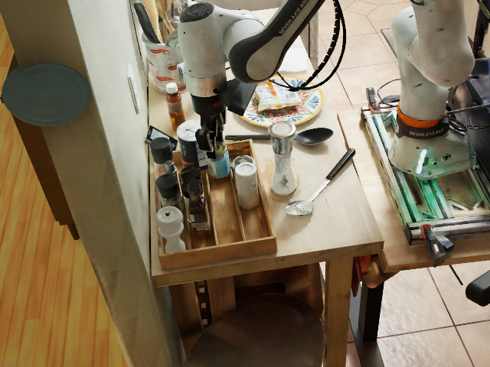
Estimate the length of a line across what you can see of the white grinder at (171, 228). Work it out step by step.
Physical size: about 5.6 cm
Endpoints: (157, 230), (183, 228)
Size in the image = sqrt((183 - 157)^2 + (230 - 228)^2) = 26 px
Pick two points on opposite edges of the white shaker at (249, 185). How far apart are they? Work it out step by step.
Physical size: about 4.7 cm
Endpoints: (237, 187), (257, 185)
Size in the image = sqrt((257 - 237)^2 + (187 - 185)^2) = 20 px
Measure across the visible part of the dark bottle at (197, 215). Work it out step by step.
Physical size: about 4.4 cm
Endpoints: (190, 217), (208, 213)
Size in the image = sqrt((208 - 190)^2 + (217 - 213)^2) = 18 px
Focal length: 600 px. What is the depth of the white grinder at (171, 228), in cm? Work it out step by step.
Distance = focal length * physical size / size in the image = 600 * 5.6 / 26 = 129.2 cm
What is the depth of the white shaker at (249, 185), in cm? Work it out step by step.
Distance = focal length * physical size / size in the image = 600 * 4.7 / 20 = 141.0 cm
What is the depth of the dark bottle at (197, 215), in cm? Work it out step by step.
Distance = focal length * physical size / size in the image = 600 * 4.4 / 18 = 146.7 cm
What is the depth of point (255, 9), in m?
2.464
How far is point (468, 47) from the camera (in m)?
1.273
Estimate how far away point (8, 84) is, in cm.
95.9
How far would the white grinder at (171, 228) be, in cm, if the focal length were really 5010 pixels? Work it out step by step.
Distance = focal length * physical size / size in the image = 5010 * 5.6 / 26 = 1079.1 cm
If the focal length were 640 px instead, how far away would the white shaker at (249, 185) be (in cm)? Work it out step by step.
Distance = focal length * physical size / size in the image = 640 * 4.7 / 20 = 150.4 cm
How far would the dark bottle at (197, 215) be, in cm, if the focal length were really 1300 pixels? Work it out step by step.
Distance = focal length * physical size / size in the image = 1300 * 4.4 / 18 = 317.8 cm
